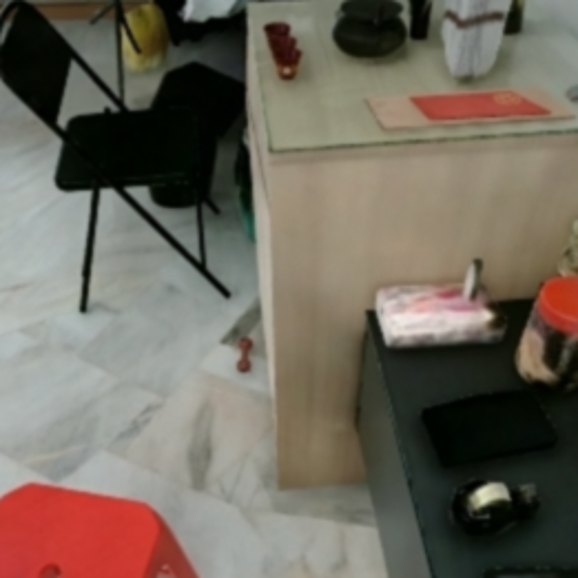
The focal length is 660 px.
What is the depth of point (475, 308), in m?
1.089
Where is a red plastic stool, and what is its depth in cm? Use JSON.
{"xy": [105, 539], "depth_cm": 100.9}
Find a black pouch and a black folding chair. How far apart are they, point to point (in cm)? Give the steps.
Black pouch: pixel (519, 428), depth ≈ 95.8 cm
Black folding chair: pixel (149, 133), depth ≈ 191.0 cm
Gap in the image plane ≈ 98.9 cm
Depth gap = 191.0 - 95.8 = 95.2 cm
Total distance = √(gap in the image plane² + depth gap²) = √(98.9² + 95.2²) = 137.3 cm
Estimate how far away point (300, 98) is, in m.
1.048
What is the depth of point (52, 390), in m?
1.792
